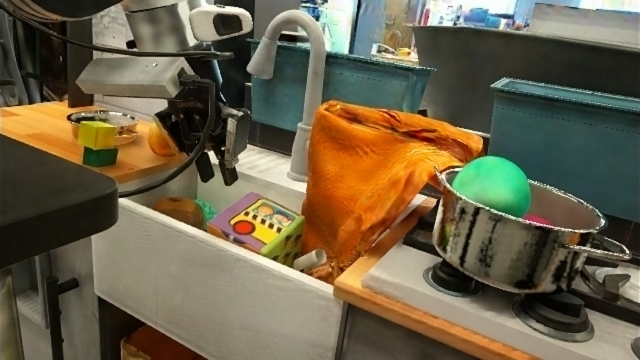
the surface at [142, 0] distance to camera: 0.464 metres.
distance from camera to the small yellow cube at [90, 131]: 0.571 metres.
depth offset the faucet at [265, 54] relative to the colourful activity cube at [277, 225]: 0.139 metres.
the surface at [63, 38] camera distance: 0.388 metres.
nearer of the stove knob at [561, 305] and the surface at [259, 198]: The stove knob at [561, 305].
